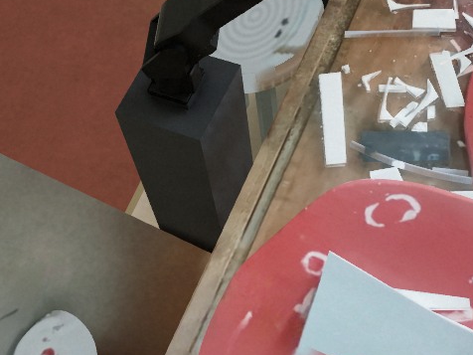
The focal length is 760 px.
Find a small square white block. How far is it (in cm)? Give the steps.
Pixel: (444, 23)
Edges: (412, 20), (454, 20)
Apparent size = 454 - 412 = 42 px
True size: about 5.8 cm
Depth = focal length * true size / apparent size = 760 * 5.8 / 42 = 105.0 cm
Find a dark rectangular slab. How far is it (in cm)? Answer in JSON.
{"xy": [419, 144], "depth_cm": 100.8}
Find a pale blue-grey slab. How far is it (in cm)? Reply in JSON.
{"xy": [395, 354], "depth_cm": 81.7}
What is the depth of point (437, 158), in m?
1.00
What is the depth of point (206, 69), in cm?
112.2
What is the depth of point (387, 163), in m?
1.00
